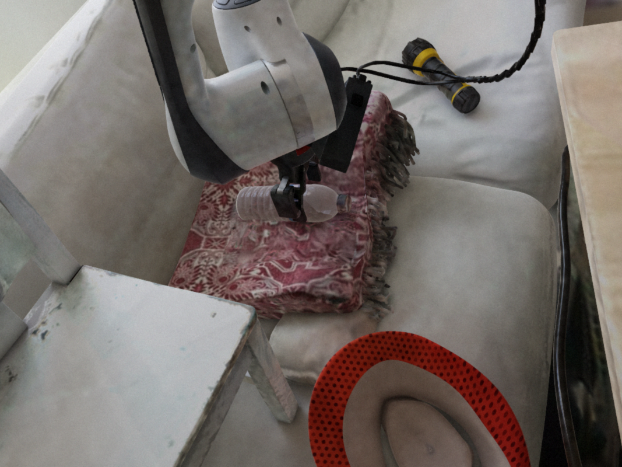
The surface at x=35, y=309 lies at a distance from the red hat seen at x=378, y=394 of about 0.449 meters.
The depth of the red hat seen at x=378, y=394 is 0.647 meters.
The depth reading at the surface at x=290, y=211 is 0.684 meters.
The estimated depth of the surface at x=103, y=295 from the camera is 0.600 meters.
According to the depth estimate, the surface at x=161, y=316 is 0.560 meters from the camera.
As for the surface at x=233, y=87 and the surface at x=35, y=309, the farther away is the surface at x=35, y=309.
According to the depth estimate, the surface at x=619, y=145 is 0.415 meters from the camera.
